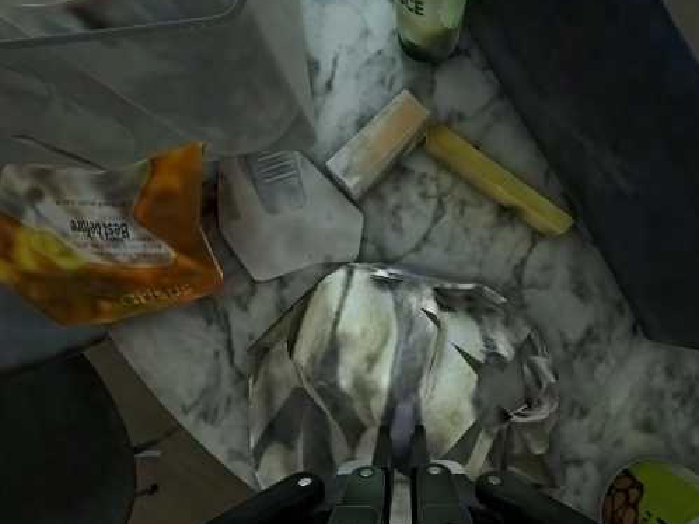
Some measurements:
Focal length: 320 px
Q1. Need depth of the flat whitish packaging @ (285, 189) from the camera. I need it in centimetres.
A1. 24 centimeters.

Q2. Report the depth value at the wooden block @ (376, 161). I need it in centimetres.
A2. 21 centimeters.

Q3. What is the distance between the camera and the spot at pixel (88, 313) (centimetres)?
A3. 25 centimeters.

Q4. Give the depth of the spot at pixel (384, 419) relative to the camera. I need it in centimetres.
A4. 15 centimeters.

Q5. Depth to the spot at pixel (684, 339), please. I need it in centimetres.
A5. 16 centimeters.

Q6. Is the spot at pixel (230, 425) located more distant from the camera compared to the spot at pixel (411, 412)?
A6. Yes.

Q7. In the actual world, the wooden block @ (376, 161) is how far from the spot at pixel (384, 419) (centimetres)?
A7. 16 centimeters.

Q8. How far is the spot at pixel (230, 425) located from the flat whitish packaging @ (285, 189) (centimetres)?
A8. 18 centimeters.

